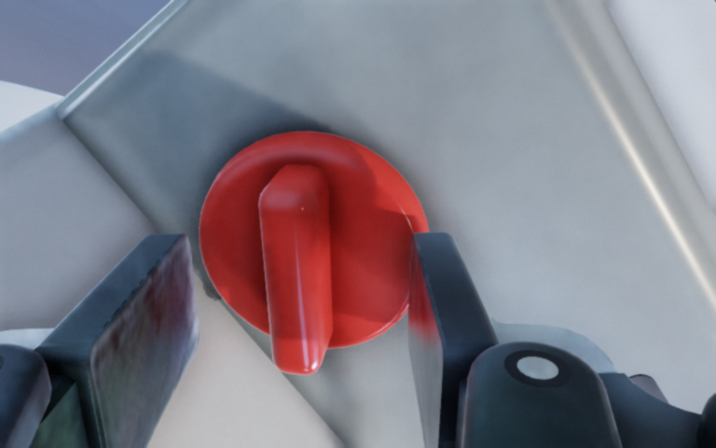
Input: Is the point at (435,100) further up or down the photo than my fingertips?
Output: up
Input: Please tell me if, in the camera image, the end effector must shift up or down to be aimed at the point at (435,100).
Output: up
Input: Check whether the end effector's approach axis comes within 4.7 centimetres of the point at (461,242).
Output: yes
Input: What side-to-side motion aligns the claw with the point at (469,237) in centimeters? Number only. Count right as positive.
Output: 3.0
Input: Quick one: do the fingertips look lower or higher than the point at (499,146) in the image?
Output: lower
